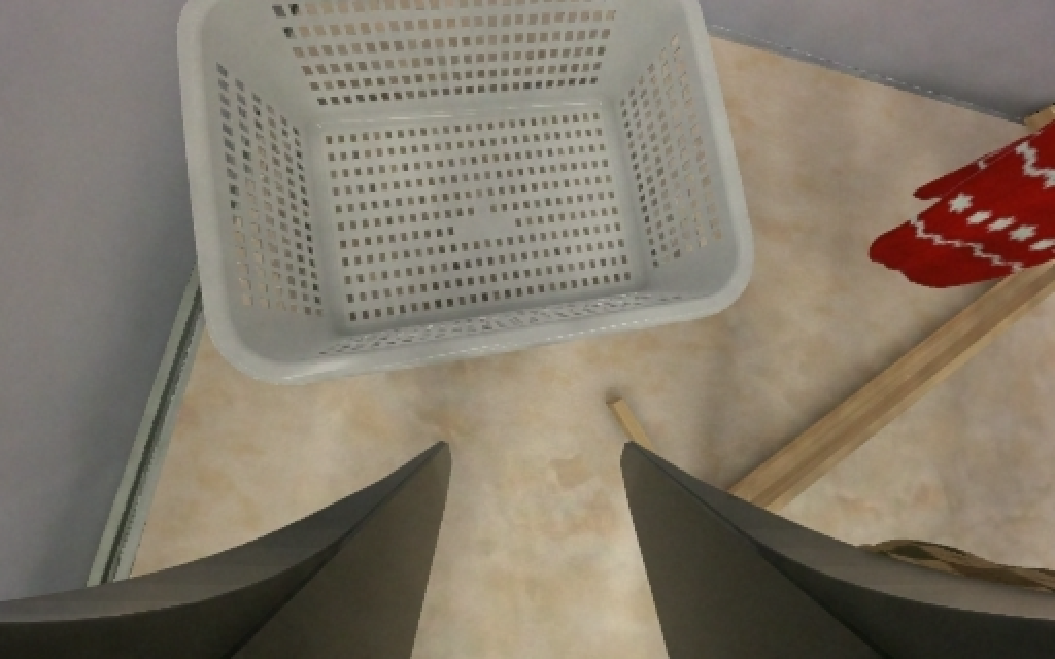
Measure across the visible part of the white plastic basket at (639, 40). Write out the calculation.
Actual size ≈ 35.2 cm
Opposite edges: (191, 197), (733, 143)
Size in pixels = √((733 − 191)² + (197 − 143)²) = 545 px
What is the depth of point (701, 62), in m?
0.28
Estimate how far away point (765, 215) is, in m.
0.40
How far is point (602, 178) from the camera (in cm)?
37.9
